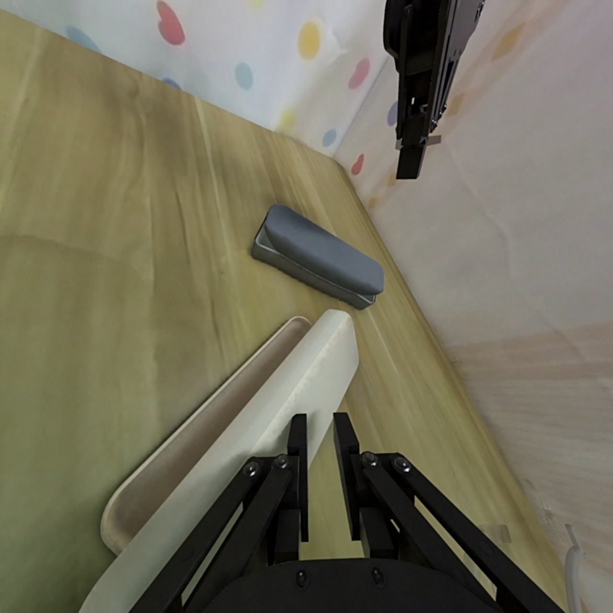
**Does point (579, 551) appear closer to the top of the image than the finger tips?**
No.

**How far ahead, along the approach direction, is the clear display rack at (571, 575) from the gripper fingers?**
In the gripper's forward direction, the gap from the tips to the clear display rack at (571, 575) measures 38 mm.

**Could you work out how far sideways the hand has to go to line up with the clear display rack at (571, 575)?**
The lateral shift required before the jaws line up with the clear display rack at (571, 575) is 209 mm right.

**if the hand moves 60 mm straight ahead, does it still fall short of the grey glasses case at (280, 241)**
yes

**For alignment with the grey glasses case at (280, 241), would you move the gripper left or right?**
In the photo, the grey glasses case at (280, 241) is found to the left of the gripper.

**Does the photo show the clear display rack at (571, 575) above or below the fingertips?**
In the photo, the clear display rack at (571, 575) is below the fingertips.

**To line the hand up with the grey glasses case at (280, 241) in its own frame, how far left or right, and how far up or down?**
To line the gripper up with the grey glasses case at (280, 241) in its own frame, it should move 32 mm left and 117 mm up.

